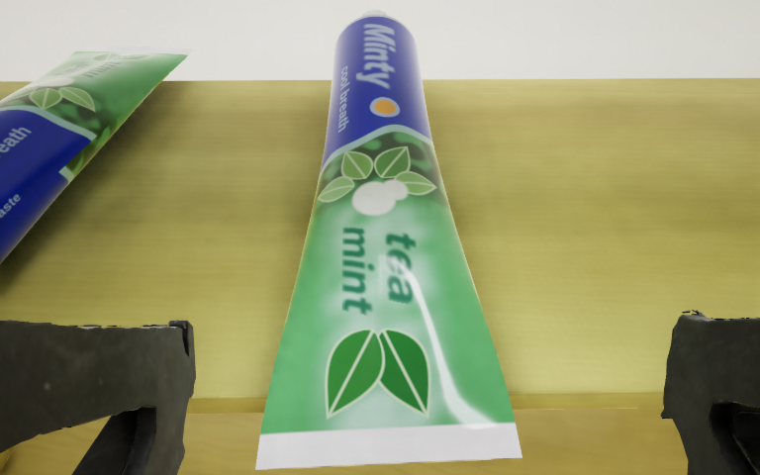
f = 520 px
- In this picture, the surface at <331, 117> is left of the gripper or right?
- Left
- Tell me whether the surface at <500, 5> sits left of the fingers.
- No
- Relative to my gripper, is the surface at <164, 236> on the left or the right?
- Left
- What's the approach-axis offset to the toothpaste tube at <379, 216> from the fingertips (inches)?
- 2.0 inches
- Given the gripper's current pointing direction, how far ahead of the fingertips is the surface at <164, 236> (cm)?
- 7.9 centimeters
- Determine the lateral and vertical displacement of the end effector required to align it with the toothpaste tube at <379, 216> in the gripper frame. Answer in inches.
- Left 0.3 inches / up 0.5 inches
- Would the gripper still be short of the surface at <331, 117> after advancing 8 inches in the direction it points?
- No
